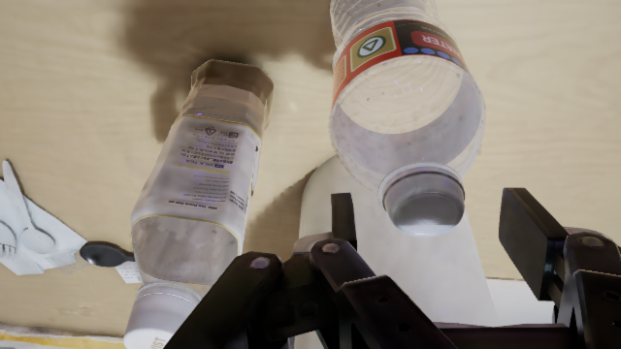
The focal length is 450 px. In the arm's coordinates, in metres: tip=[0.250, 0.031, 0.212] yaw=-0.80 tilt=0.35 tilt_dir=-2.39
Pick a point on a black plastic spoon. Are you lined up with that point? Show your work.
Black plastic spoon: at (111, 258)
Spot straight below the gripper: (380, 11)
Error right in the image ≈ -0.292 m
Error up in the image ≈ -0.265 m
Image right, in the arm's axes = (cos(yaw), sin(yaw)) = (cos(-0.80), sin(-0.80)) = (0.697, -0.717)
Image up, in the arm's axes = (-sin(yaw), cos(yaw)) = (0.717, 0.697)
Move = error right × image right + error up × image up = -0.292 × (0.697, -0.717) + (-0.265) × (0.717, 0.697) = (-0.394, 0.025) m
Target = tip + move = (0.250, 0.031) + (-0.394, 0.025) = (-0.144, 0.056) m
Distance to move = √((-0.394)² + 0.025²) = 0.395 m
Lined up (within 0.02 m)? 0.395 ≥ 0.02, so no
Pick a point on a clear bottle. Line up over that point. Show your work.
Clear bottle: at (403, 111)
Spot straight below the gripper: (380, 11)
Error right in the image ≈ -0.005 m (measured in the arm's xy plane; from this camera angle, the point appears right of the landing spot)
Error up in the image ≈ 0.026 m (measured in the arm's xy plane; from this camera angle, the point appears below the landing spot)
Image right, in the arm's axes = (cos(yaw), sin(yaw)) = (cos(-0.80), sin(-0.80)) = (0.697, -0.717)
Image up, in the arm's axes = (-sin(yaw), cos(yaw)) = (0.717, 0.697)
Move = error right × image right + error up × image up = -0.005 × (0.697, -0.717) + 0.026 × (0.717, 0.697) = (0.015, 0.022) m
Target = tip + move = (0.250, 0.031) + (0.015, 0.022) = (0.265, 0.053) m
Distance to move = √(0.015² + 0.022²) = 0.027 m
Lined up already (within 0.02 m)? 0.027 ≥ 0.02, so no
